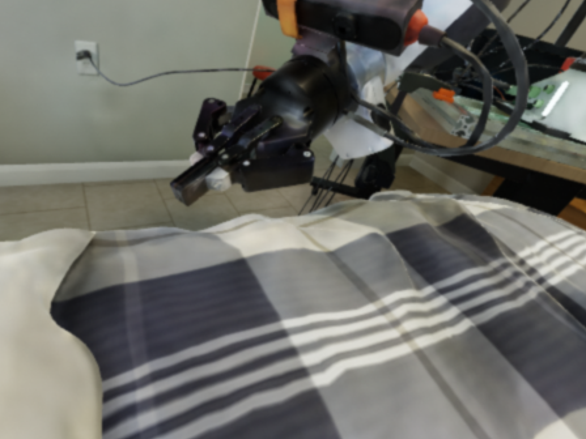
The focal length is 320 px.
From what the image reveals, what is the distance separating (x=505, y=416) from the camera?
0.683 feet

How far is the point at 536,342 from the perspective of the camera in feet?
0.83

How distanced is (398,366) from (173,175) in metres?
1.50

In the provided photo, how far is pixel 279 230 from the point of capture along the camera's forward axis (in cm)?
27.0

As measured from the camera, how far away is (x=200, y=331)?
17.5 centimetres

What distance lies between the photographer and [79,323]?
0.574 feet

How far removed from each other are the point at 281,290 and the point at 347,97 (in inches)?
7.33

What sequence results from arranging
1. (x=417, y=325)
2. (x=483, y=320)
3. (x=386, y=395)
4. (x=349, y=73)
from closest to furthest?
1. (x=386, y=395)
2. (x=417, y=325)
3. (x=483, y=320)
4. (x=349, y=73)

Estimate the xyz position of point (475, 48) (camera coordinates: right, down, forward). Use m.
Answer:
(0.475, -0.462, 0.901)

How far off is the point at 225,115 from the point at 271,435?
0.24 m

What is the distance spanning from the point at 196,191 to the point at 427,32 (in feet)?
0.63

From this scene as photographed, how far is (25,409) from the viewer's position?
98mm

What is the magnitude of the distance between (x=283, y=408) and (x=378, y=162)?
0.70 m

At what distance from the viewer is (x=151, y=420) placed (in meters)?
0.14

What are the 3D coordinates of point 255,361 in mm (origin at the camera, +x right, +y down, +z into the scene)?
(-21, 72, 170)

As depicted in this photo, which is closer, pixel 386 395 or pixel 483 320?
pixel 386 395

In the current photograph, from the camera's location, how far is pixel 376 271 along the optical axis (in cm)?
26.0

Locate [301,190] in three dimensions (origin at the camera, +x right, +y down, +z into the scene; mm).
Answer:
(28, -174, 1808)

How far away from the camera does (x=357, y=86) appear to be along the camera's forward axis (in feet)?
0.97

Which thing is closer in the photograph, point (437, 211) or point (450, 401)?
point (450, 401)

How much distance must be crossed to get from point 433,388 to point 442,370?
0.02m

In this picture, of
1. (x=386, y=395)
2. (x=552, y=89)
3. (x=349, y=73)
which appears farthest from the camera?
(x=552, y=89)
